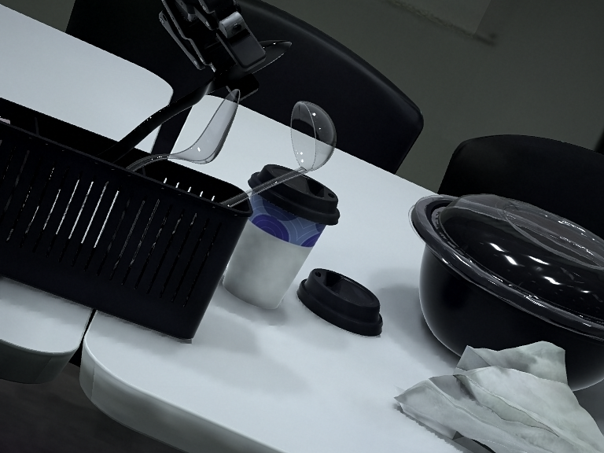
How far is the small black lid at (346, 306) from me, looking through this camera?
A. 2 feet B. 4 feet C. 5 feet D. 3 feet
C.
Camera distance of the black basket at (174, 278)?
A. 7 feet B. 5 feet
B.
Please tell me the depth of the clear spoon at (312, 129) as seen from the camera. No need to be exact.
5 feet.
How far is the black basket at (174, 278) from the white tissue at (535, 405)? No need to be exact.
1 foot.
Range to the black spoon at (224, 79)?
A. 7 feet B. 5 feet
B.
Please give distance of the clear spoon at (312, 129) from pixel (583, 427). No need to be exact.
1 foot.
